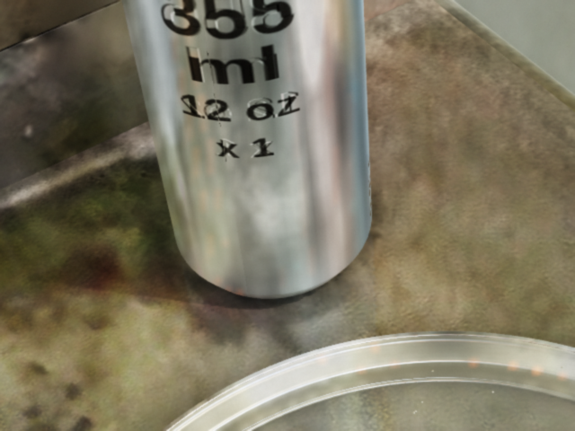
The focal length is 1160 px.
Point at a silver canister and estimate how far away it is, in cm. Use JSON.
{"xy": [260, 96], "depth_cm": 26.4}
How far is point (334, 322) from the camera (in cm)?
31.6
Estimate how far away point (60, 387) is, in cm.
30.9
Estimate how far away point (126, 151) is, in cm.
37.0
